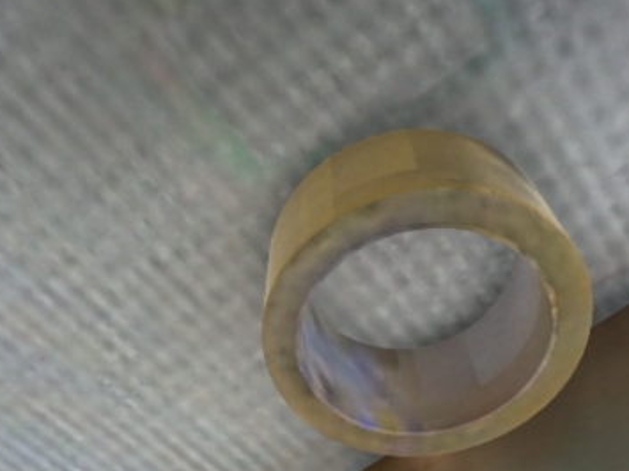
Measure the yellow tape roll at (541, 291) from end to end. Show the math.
True span ≈ 9.6 cm
Opposite edges: (277, 389), (548, 208)
Apparent span = √((548 − 277)² + (389 − 208)²) = 326 px
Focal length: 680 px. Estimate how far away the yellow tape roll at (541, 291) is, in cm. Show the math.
Depth = focal length × true span / apparent span = 680 × 9.6 / 326 = 20.0 cm
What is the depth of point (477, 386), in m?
0.233
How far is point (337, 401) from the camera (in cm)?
22.4
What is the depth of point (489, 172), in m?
0.191
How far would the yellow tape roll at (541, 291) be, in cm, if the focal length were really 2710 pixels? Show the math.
Depth = focal length × true span / apparent span = 2710 × 9.6 / 326 = 79.8 cm
